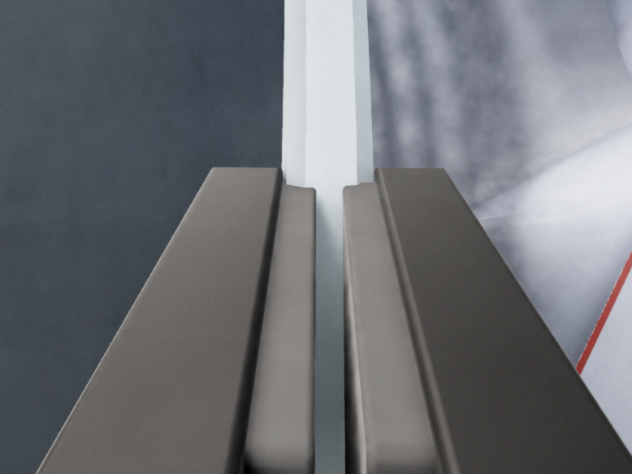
Input: What's the depth to the point at (89, 298)?
Output: About 160 mm
Input: The point at (583, 56) or the point at (31, 229), which one's closer?
Output: The point at (583, 56)
Input: How far is the point at (566, 225) located from the point at (583, 56)?
Output: About 48 mm
Input: How far is the point at (32, 308) from where the picture was taken?
Output: About 158 mm
Input: Give the depth of the point at (566, 225) relative to the camera.
Output: About 103 mm
